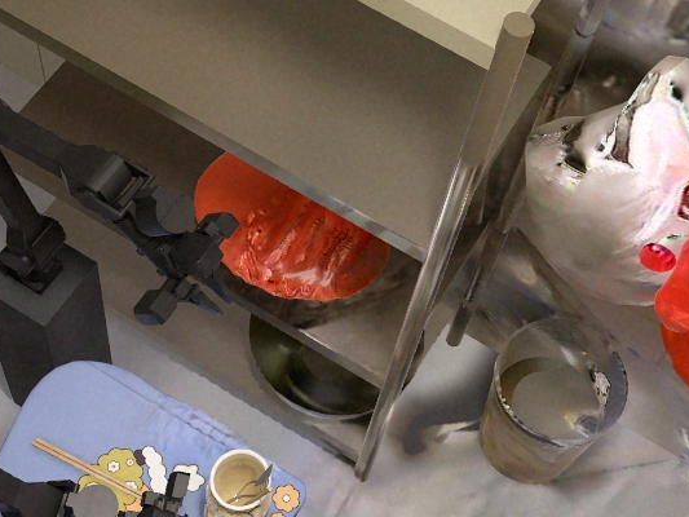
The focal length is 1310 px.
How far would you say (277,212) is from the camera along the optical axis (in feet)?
7.08

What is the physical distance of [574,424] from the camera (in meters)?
2.43

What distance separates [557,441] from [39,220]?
96.7cm

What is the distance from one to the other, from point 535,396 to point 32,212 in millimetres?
1017

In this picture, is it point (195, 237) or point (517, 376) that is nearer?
point (195, 237)

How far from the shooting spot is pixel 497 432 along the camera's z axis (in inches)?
95.65

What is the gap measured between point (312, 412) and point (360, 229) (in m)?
0.42

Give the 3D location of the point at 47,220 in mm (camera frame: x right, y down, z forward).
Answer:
(-452, -58, 1985)

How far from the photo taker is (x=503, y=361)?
2416 mm

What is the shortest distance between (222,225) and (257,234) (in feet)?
1.19

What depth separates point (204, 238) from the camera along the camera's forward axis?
1718 millimetres

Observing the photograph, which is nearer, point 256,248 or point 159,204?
point 159,204

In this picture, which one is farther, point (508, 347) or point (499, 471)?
point (499, 471)

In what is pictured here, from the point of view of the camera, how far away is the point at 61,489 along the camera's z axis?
1735mm

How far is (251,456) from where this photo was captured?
72.33 inches

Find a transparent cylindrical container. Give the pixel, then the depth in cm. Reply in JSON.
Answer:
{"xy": [551, 380], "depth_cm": 247.0}

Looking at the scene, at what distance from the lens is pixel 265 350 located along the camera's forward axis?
239.7cm

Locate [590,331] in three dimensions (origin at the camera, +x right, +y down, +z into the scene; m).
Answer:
(0.449, 0.134, 2.389)
